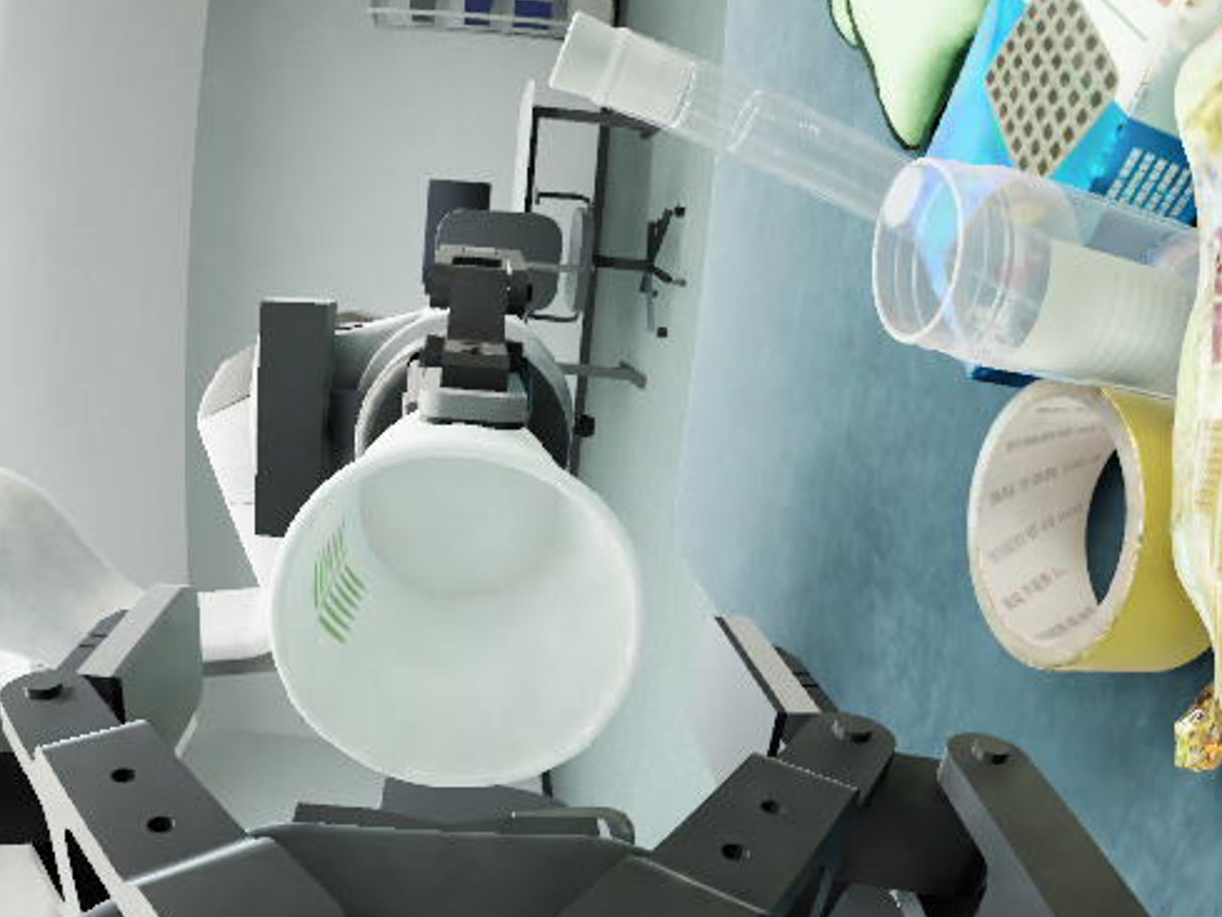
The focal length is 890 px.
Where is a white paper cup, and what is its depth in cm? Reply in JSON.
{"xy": [446, 600], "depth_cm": 23.8}
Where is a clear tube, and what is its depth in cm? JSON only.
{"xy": [838, 166], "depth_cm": 19.3}
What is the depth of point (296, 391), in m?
0.318
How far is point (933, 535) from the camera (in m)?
0.394
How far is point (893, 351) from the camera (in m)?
0.442
